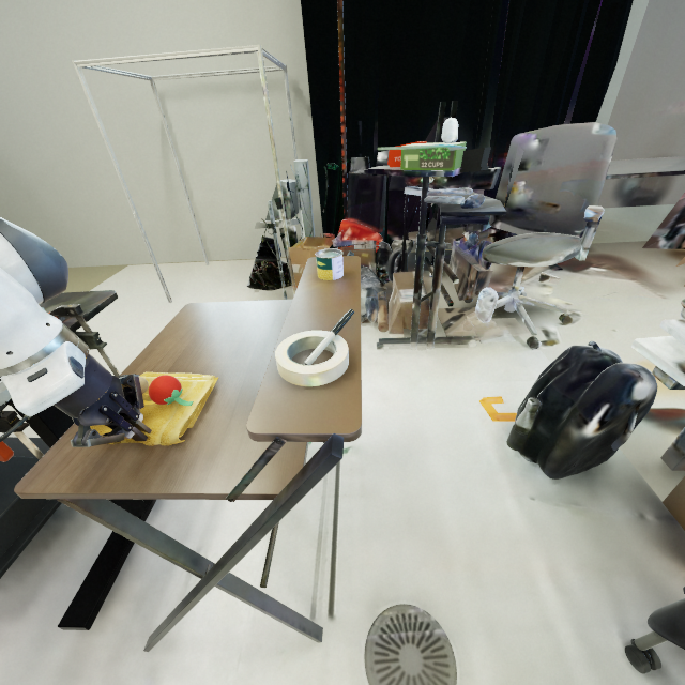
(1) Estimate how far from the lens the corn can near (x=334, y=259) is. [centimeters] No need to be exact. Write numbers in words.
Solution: seventy-five centimetres
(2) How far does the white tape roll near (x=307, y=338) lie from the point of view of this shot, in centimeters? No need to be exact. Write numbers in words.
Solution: fifty-three centimetres
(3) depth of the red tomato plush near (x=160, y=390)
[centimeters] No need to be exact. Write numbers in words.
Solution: fifty-eight centimetres
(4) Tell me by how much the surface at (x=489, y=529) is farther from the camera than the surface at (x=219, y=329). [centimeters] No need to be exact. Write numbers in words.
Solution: twenty-one centimetres
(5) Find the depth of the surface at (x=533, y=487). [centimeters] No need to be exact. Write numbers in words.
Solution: one hundred nineteen centimetres
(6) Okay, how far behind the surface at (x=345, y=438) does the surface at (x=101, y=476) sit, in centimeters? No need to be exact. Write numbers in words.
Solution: twelve centimetres
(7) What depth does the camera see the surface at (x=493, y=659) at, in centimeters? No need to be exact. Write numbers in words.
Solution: eighty-three centimetres
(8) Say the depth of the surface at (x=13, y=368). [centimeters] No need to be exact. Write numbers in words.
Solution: thirty-eight centimetres
